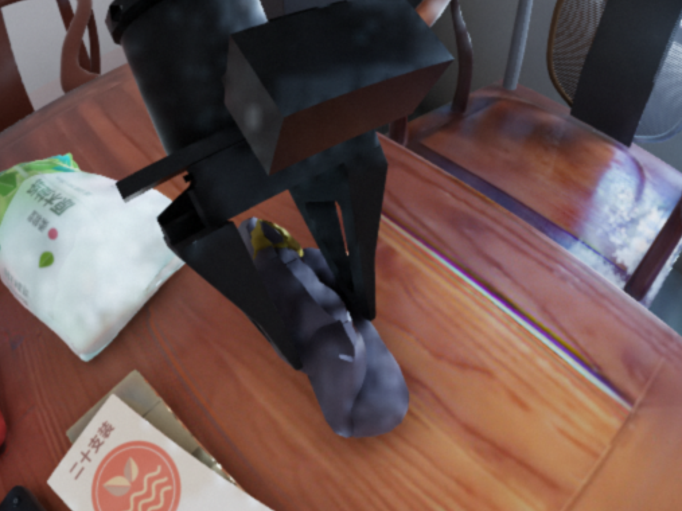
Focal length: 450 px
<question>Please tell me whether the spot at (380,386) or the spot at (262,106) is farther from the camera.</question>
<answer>The spot at (380,386).</answer>
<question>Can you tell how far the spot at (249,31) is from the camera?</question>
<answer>Approximately 7.9 cm.</answer>
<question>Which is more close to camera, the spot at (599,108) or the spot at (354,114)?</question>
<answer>The spot at (354,114).</answer>
